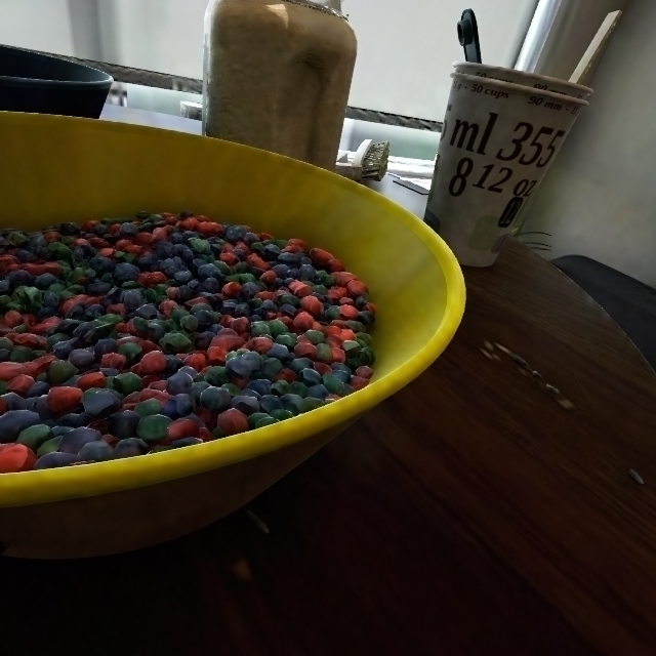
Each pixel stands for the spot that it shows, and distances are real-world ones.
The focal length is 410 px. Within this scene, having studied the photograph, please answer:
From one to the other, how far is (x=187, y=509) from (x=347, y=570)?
5.8cm

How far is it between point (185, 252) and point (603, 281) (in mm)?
1507

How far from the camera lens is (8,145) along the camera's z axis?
14.6cm

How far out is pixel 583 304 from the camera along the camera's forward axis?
0.922 ft

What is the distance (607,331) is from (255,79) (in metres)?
0.274

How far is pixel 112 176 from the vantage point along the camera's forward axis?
0.551 ft

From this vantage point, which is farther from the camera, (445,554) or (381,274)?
(381,274)

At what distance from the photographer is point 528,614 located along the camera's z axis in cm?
10.2

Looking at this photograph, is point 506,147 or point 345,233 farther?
point 506,147

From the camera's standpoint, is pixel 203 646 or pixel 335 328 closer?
pixel 203 646

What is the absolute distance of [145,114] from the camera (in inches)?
21.75

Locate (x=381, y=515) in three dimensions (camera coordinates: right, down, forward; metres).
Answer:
(0.015, 0.054, 0.117)

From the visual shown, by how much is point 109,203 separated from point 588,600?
0.210 m

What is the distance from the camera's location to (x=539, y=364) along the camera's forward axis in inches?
8.03

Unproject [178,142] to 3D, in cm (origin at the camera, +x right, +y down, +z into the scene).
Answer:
(-6.3, -7.8, 17.4)

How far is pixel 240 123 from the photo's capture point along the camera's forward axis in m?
0.280

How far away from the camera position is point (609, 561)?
119mm
